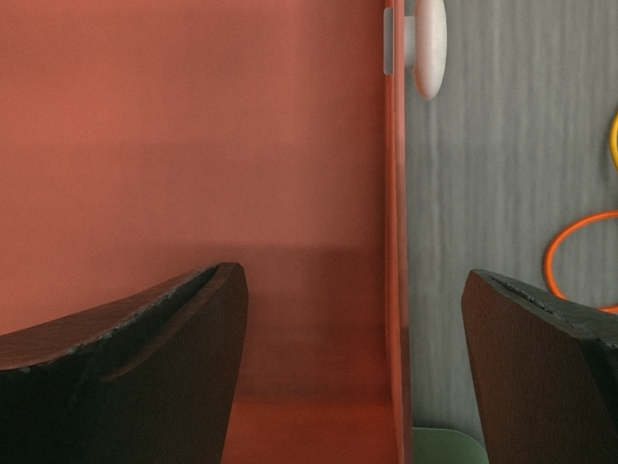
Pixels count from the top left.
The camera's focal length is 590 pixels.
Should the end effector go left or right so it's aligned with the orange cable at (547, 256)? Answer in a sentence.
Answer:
The lateral correction needed for the orange cable at (547, 256) is to the right.
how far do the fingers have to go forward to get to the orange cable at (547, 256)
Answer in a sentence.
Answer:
The approach depth from the fingertips to the orange cable at (547, 256) is about 2.8 centimetres.
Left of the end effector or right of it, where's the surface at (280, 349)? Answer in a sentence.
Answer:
The surface at (280, 349) lies to the gripper's left.
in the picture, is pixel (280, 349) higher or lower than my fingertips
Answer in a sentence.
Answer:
Pixel (280, 349) is lower in the picture.
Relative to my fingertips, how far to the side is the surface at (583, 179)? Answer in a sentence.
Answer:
Lining my fingers up with the surface at (583, 179) takes a sideways move of 6.1 centimetres to the right.
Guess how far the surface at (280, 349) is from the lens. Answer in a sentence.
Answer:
Looking through the camera, the surface at (280, 349) is about 16.3 centimetres away.
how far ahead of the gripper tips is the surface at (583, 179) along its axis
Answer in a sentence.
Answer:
For the fingertips to be even with the surface at (583, 179), the arm must advance 4.3 centimetres.
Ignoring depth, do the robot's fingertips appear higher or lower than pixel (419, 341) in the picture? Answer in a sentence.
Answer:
In the picture, the robot's fingertips appear higher than pixel (419, 341).
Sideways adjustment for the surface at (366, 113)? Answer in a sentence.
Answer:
The lateral offset of the surface at (366, 113) from the gripper fingertips is 0.3 centimetres to the right.
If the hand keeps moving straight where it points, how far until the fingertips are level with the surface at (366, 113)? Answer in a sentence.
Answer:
Counting only the direction the gripper points, the surface at (366, 113) is ahead of the jaw tips by 5.5 centimetres.
